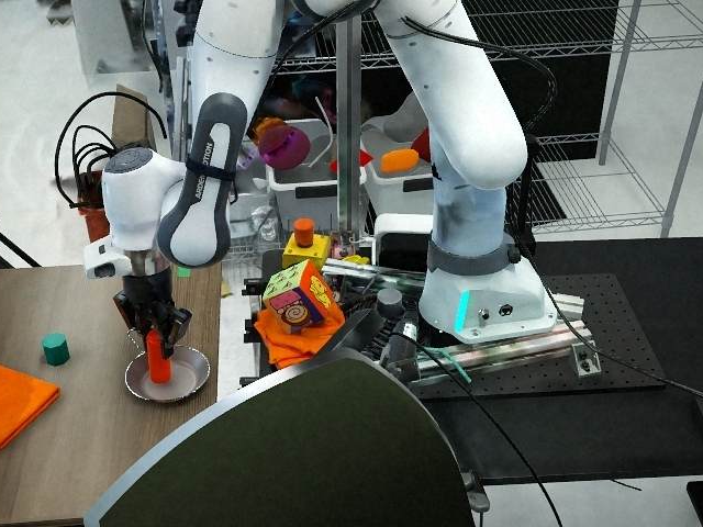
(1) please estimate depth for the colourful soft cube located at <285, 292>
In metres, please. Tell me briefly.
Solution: 1.56 m, roughly.
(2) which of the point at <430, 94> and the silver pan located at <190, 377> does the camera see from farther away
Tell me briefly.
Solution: The silver pan located at <190, 377> is more distant.
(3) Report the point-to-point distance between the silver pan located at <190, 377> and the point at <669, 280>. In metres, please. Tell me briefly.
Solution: I get 0.88 m.
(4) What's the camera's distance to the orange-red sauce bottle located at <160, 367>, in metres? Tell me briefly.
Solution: Maybe 1.56 m.
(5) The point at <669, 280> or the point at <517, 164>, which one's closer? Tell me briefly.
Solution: It's the point at <517, 164>.
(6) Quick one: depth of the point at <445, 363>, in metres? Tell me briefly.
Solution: Roughly 1.51 m from the viewpoint.
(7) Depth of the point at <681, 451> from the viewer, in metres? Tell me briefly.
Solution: Approximately 1.42 m.
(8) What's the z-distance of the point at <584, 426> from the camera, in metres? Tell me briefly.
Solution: Somewhere near 1.46 m.
